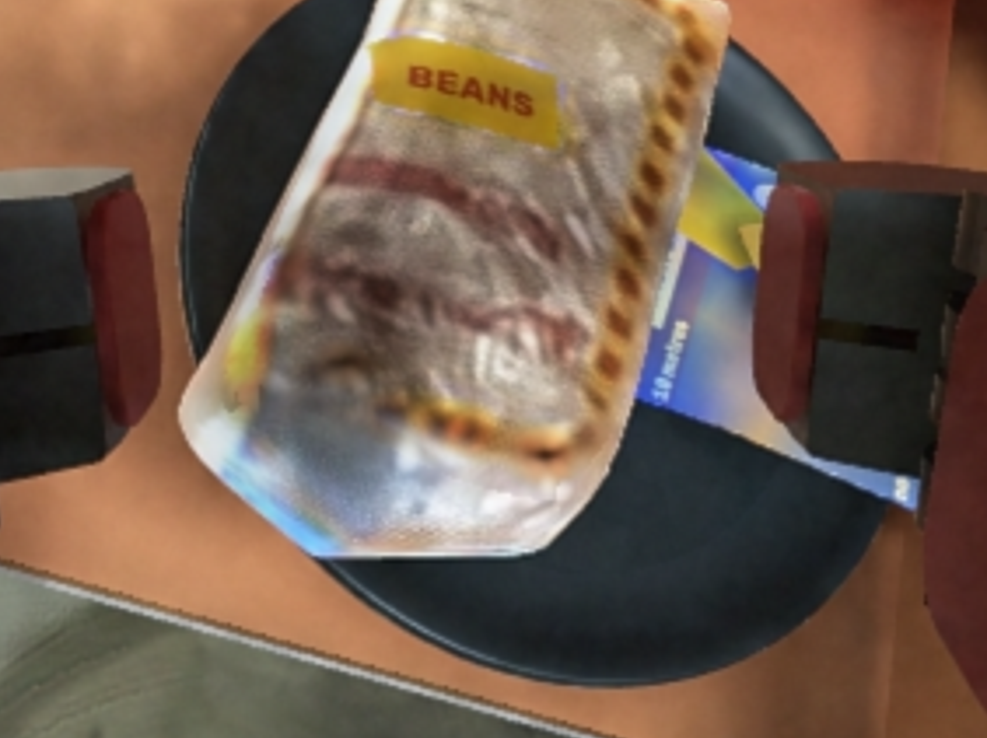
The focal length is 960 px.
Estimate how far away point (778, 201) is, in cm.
14.7
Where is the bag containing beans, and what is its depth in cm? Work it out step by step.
Location: (509, 152)
Opposite edges: (294, 173), (647, 339)
Size in pixels = sqrt((647 - 294)^2 + (339 - 173)^2) = 390 px
Actual size: about 10.1 cm
Depth = focal length * actual size / size in pixels = 960 * 10.1 / 390 = 24.9 cm
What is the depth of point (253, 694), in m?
0.462
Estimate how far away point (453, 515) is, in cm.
22.7
